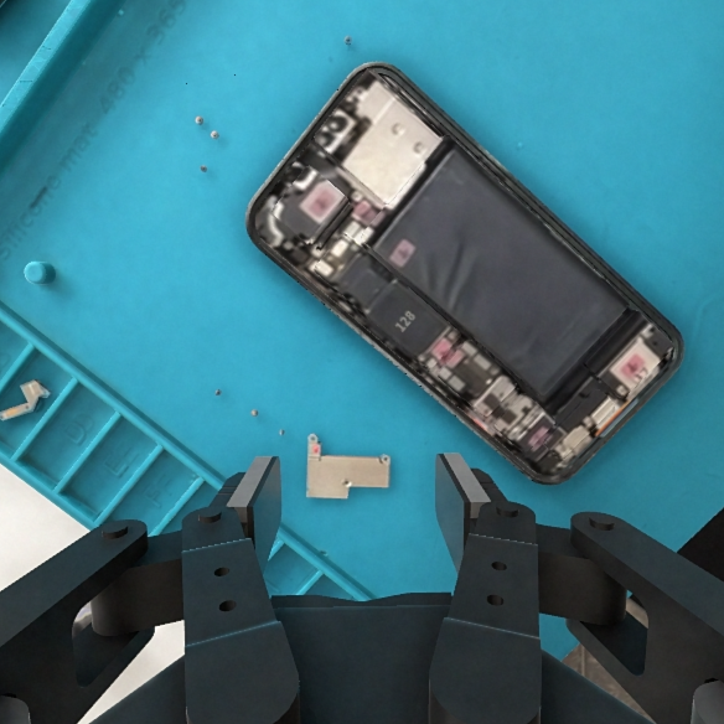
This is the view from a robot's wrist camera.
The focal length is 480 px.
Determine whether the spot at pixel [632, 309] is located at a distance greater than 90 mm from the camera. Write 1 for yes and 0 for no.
1

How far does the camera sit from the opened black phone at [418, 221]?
Around 159 mm

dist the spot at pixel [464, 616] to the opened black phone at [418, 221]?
Around 123 mm

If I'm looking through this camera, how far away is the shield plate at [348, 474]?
Around 181 mm

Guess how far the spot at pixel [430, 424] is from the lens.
Around 179 mm

